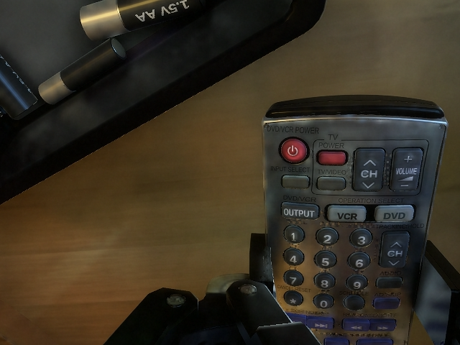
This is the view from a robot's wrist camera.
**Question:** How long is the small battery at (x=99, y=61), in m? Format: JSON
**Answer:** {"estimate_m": 0.043}

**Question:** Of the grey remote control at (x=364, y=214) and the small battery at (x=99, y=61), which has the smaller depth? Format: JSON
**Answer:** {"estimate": "grey remote control"}

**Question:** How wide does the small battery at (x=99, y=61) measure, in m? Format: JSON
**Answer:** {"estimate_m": 0.010}

